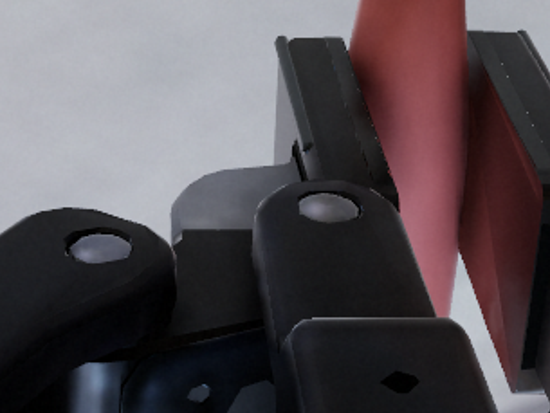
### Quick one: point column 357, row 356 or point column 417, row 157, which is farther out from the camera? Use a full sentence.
Between point column 417, row 157 and point column 357, row 356, the more distant from the lens is point column 417, row 157.

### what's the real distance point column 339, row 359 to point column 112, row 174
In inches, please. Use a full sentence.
Going straight from point column 339, row 359 to point column 112, row 174 covers 6.4 inches.

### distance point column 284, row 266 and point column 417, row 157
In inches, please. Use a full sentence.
Going straight from point column 284, row 266 to point column 417, row 157 covers 1.8 inches.

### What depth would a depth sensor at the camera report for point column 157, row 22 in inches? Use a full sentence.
Looking through the camera, point column 157, row 22 is about 9.9 inches away.

